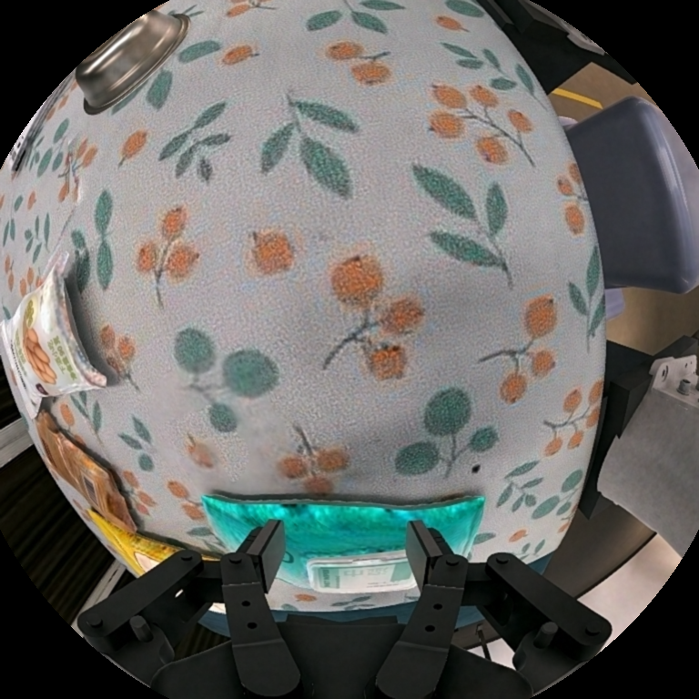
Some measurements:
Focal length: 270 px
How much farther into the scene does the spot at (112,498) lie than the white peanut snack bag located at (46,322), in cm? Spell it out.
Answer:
six centimetres
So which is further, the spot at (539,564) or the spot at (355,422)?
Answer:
the spot at (539,564)
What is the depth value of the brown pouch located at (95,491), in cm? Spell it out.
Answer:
fifteen centimetres
